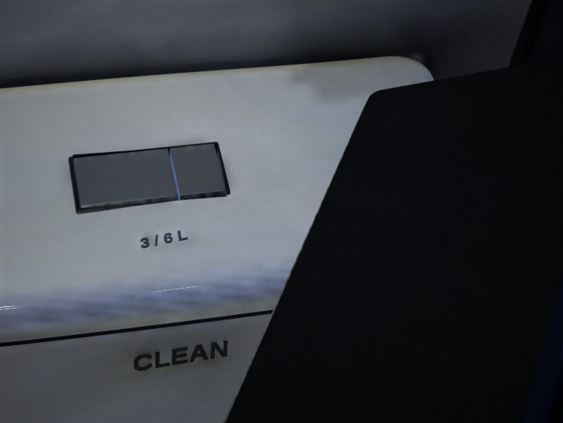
- the spot at [341, 419] depth value: 305 millimetres
- the spot at [342, 344] depth estimate: 323 millimetres
- distance between the spot at [341, 419] and the spot at [174, 174]: 518 millimetres
- the spot at [535, 375]–the spot at [171, 126] distance: 570 millimetres
